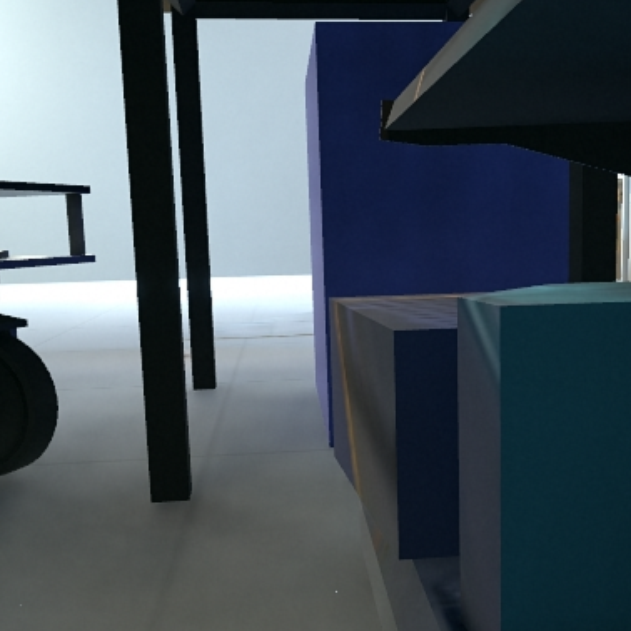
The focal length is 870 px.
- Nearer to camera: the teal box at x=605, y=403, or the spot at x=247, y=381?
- The teal box at x=605, y=403, it seems.
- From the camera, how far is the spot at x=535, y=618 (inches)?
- It's roughly 11.7 in from the lens.
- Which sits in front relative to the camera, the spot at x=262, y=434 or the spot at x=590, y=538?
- Pretty sure it's the spot at x=590, y=538.
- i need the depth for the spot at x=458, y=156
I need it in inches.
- I'd say 48.2 in.
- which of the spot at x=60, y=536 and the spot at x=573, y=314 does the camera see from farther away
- I think the spot at x=60, y=536.
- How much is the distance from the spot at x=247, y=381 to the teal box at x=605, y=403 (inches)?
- My estimate is 62.0 in.
